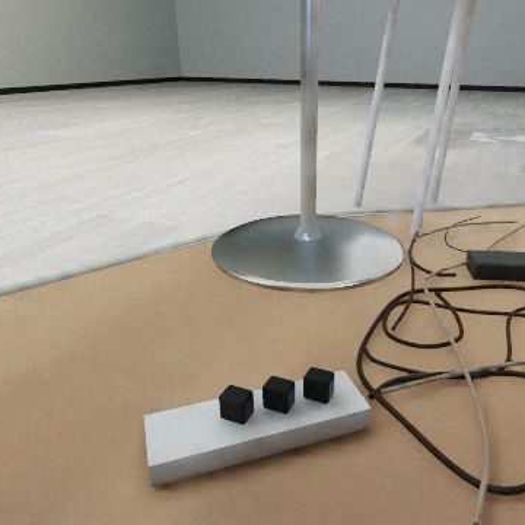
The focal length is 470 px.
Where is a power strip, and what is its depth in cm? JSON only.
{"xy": [261, 414], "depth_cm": 49.7}
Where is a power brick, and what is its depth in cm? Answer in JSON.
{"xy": [503, 270], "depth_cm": 85.1}
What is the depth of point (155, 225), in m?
1.12
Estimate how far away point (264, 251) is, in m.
0.93
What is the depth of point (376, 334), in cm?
69.6
